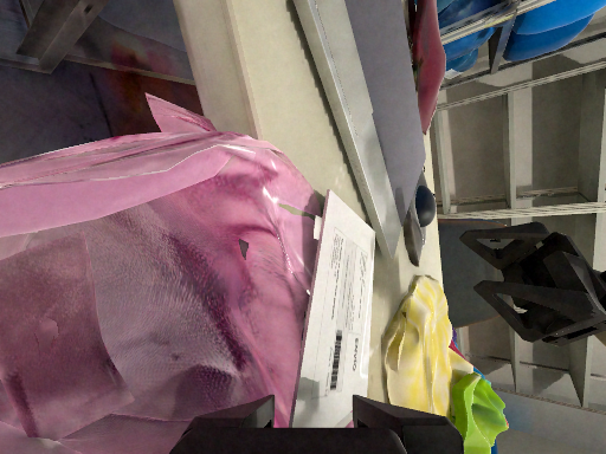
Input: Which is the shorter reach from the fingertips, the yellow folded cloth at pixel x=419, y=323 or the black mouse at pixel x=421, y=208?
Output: the yellow folded cloth
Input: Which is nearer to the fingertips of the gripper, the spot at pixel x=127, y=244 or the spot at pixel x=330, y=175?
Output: the spot at pixel x=330, y=175
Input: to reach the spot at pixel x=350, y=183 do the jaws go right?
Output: yes
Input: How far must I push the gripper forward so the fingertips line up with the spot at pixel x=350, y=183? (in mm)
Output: approximately 72 millimetres
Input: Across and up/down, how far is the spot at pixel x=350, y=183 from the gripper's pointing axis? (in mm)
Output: right 38 millimetres, up 153 millimetres
